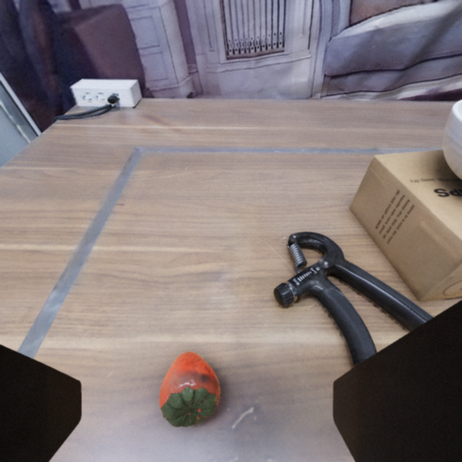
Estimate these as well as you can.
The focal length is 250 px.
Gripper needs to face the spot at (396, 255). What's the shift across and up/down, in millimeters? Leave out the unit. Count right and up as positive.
(194, 20)

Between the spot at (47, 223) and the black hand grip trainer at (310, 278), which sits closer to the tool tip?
black hand grip trainer

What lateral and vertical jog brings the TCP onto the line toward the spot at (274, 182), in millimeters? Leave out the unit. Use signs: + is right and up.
(78, 126)

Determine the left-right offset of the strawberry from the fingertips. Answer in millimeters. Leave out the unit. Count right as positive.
-21

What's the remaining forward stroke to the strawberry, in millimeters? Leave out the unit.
91

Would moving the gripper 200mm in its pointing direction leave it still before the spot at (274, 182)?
yep

